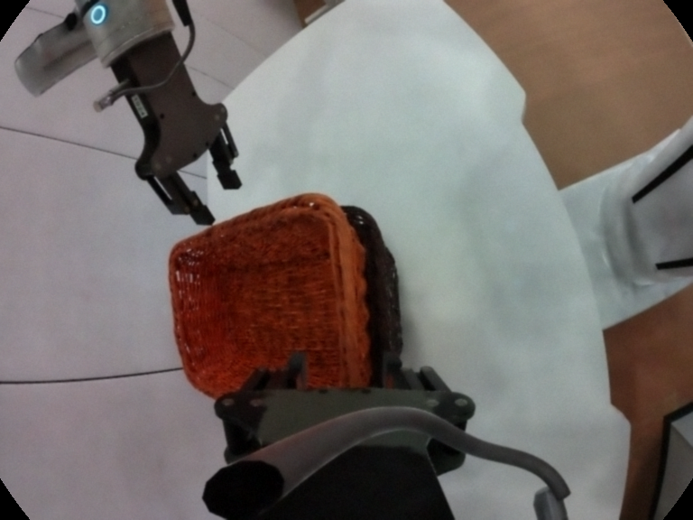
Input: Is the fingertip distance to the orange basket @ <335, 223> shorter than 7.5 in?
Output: yes
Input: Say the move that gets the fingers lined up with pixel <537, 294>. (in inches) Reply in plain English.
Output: 7.4 in right and 1.1 in up, then it's aligned.
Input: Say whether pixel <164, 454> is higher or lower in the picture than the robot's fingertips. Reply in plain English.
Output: Pixel <164, 454> is lower in the picture.
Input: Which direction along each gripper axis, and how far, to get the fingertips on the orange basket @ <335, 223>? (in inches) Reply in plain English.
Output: In the gripper frame, the offset from the fingertips to the orange basket @ <335, 223> is 0.3 in left, 3.4 in up and 1.2 in forward.
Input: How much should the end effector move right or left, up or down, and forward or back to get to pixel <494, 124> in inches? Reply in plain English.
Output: 6.6 in right, 8.5 in up and 4.4 in forward, gripper frame.
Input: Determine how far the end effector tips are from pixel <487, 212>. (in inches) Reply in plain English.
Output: About 8.6 in.
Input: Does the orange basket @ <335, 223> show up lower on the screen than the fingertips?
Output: No.
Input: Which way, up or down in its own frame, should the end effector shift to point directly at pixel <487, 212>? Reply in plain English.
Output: For pointing at pixel <487, 212>, the required vertical shift in the tool frame is up.
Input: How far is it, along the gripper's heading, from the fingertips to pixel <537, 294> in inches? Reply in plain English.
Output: 3.2 in ahead.
